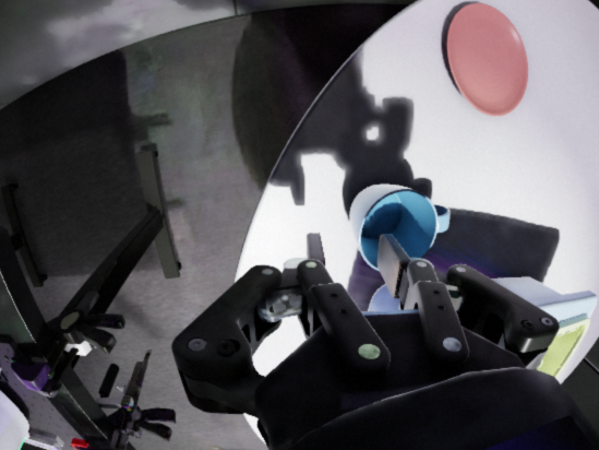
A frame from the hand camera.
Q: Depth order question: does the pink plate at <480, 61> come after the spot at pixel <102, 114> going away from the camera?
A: No.
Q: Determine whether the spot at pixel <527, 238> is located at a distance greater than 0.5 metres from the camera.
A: No.
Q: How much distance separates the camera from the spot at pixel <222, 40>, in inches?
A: 40.2 inches.
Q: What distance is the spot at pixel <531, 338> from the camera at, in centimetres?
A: 7.5 centimetres.
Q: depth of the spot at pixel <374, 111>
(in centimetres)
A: 19.5 centimetres.
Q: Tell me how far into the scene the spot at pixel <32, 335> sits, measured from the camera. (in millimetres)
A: 255 millimetres.
